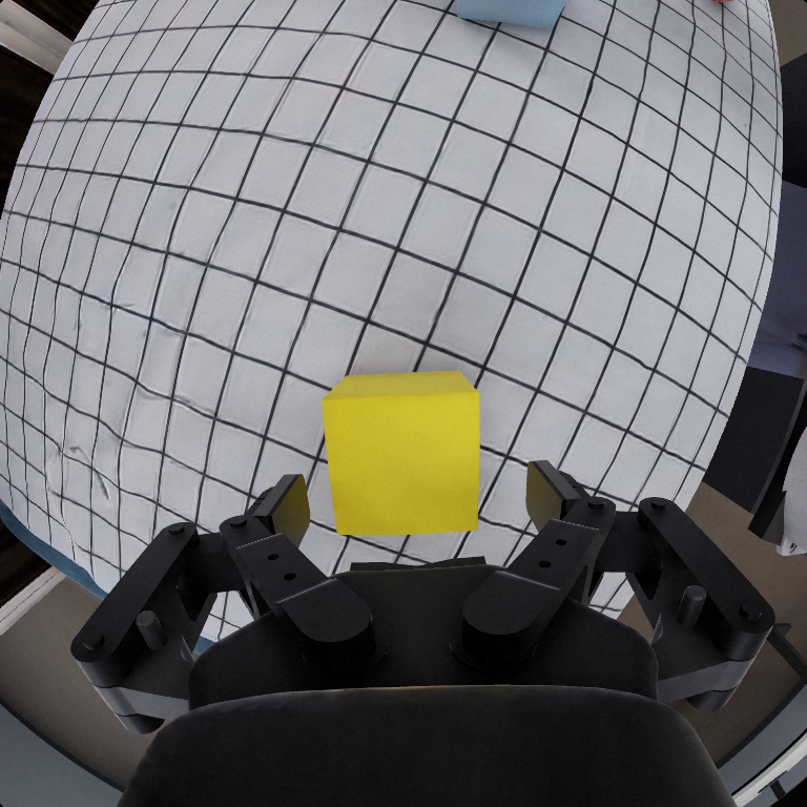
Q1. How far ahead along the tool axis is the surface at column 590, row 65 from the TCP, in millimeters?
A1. 94 mm

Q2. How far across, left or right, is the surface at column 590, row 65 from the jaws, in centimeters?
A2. Right: 12.8 cm

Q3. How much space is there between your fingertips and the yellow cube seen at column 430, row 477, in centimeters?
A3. 2.9 cm

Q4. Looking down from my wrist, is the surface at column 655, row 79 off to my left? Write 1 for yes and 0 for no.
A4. 0

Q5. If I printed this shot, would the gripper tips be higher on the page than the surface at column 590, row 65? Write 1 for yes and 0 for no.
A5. 0

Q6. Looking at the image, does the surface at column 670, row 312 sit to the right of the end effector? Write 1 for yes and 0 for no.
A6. 1

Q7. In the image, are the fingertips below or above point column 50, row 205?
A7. Below

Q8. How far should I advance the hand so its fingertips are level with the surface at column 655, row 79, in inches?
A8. 3.7 in

